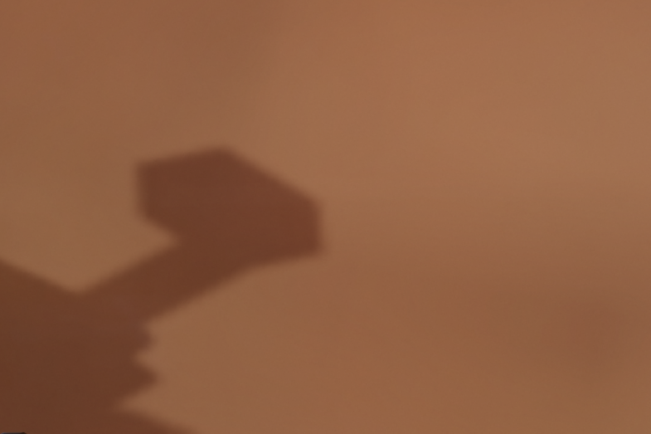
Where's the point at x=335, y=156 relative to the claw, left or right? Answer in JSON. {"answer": "left"}
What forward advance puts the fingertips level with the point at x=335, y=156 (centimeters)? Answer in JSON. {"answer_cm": 22.7}
